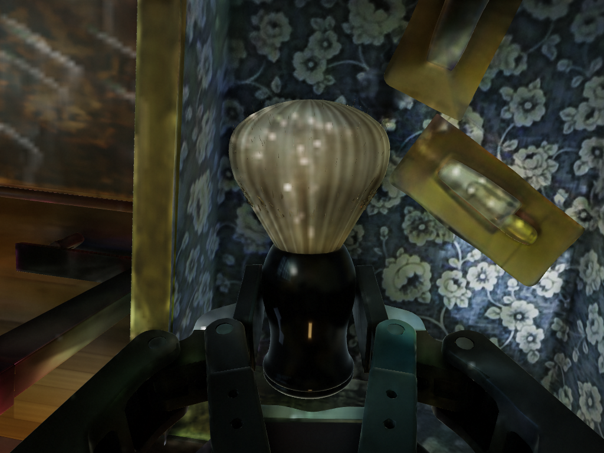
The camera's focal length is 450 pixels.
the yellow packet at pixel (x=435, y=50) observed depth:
17.0 cm
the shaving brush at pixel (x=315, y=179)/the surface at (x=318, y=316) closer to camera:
the shaving brush at pixel (x=315, y=179)
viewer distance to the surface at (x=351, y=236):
19.0 cm
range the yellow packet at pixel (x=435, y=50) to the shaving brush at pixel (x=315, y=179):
7.8 cm
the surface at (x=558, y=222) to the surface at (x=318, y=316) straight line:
10.4 cm
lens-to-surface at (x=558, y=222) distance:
17.9 cm
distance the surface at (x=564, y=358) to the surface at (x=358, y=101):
13.5 cm
